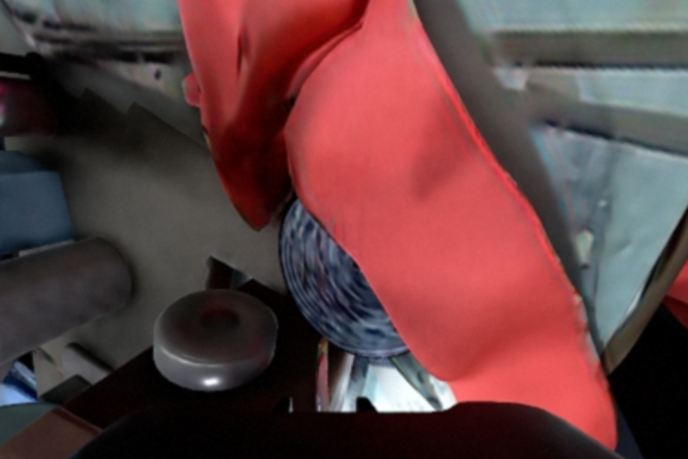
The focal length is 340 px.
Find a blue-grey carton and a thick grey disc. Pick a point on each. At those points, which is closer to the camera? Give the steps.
Blue-grey carton: pixel (17, 206), depth ≈ 29.5 cm
Thick grey disc: pixel (197, 346), depth ≈ 17.0 cm
Compare the depths: 17.0 < 29.5
Answer: thick grey disc
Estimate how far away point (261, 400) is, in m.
0.18
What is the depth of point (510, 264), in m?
0.14
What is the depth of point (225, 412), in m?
0.03
